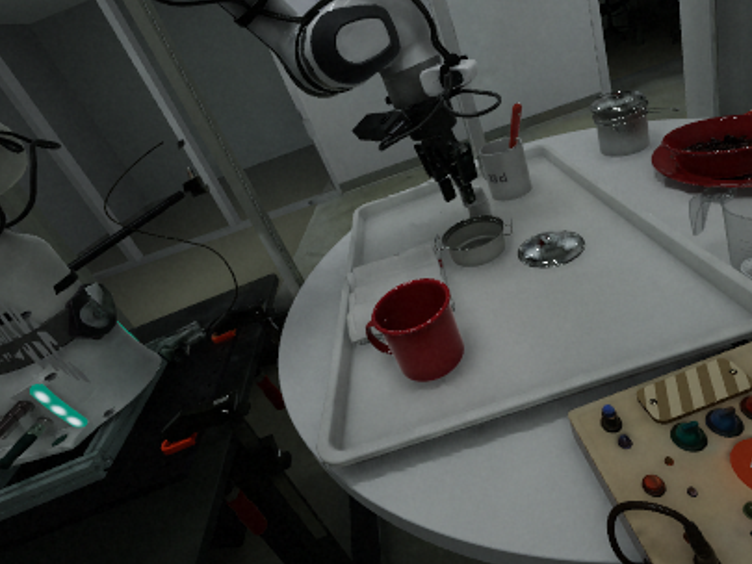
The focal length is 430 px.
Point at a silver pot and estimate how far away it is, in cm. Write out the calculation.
Pixel: (474, 242)
Opposite edges: (442, 241), (505, 241)
Span in the image = 505 - 442 = 63 px
Physical span ≈ 10.0 cm
Distance from the camera = focal length × physical span / span in the image = 430 × 10.0 / 63 = 68.3 cm
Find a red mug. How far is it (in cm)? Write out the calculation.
Pixel: (403, 325)
Opposite edges: (400, 284), (426, 382)
Span in the image = √((426 - 400)² + (382 - 284)²) = 101 px
Physical span ≈ 11.4 cm
Distance from the camera = focal length × physical span / span in the image = 430 × 11.4 / 101 = 48.5 cm
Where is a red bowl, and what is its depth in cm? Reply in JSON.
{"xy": [713, 167], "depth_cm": 60.8}
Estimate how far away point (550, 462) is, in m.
0.354
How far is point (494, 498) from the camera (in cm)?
34.4
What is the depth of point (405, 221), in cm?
87.7
